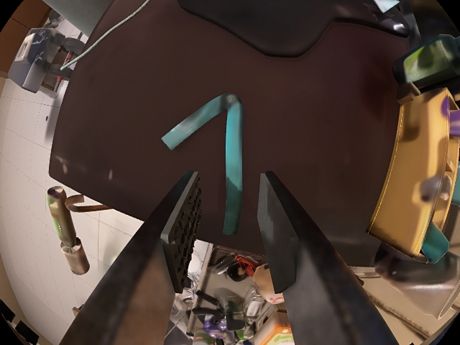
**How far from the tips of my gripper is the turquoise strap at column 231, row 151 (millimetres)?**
41 mm.

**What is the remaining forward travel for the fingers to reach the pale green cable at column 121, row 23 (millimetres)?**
75 mm.

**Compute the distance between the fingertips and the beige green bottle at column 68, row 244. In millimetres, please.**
213 mm.

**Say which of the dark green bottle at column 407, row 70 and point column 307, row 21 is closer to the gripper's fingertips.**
Point column 307, row 21.

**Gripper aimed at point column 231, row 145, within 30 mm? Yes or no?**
Yes.

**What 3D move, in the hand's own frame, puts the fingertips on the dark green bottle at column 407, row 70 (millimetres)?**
Right: 176 mm, up: 103 mm, forward: 45 mm.

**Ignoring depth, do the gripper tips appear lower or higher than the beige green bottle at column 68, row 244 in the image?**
Higher.

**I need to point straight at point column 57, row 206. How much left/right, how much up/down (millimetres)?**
Left: 179 mm, down: 36 mm.

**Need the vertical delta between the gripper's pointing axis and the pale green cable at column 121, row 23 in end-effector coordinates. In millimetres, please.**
Up: 141 mm.

